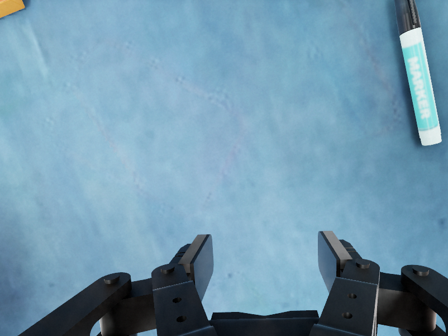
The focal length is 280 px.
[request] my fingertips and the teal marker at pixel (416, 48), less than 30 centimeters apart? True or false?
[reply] true
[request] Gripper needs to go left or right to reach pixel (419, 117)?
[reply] right
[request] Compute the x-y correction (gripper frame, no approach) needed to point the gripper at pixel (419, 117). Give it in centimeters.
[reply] right by 14.0 centimeters, up by 7.6 centimeters
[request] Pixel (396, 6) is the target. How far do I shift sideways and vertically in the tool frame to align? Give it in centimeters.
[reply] right by 11.4 centimeters, up by 17.1 centimeters
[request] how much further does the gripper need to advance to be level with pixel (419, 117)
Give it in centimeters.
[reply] 12.1 centimeters
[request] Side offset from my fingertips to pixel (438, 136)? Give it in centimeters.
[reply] right by 15.6 centimeters
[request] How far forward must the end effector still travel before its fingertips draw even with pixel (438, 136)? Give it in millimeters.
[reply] 117 millimeters
